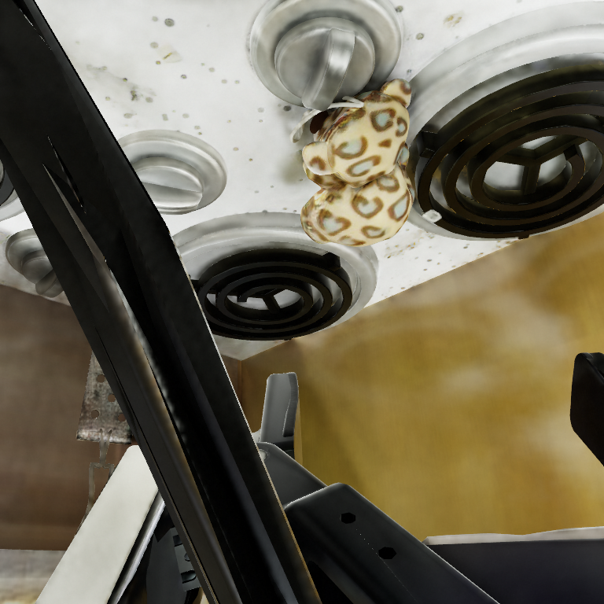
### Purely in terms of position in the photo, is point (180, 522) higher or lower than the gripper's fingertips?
Lower.

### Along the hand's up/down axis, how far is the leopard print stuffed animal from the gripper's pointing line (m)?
0.042 up

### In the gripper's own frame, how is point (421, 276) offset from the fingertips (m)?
0.039 right; 0.029 down; 0.205 forward

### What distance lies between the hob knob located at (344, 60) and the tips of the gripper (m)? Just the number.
0.107

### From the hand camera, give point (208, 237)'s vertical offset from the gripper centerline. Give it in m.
0.007 up

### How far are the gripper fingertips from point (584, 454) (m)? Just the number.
0.160

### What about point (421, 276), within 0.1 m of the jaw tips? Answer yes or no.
No.

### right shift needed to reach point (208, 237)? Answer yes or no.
No.

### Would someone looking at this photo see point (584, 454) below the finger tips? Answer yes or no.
Yes.

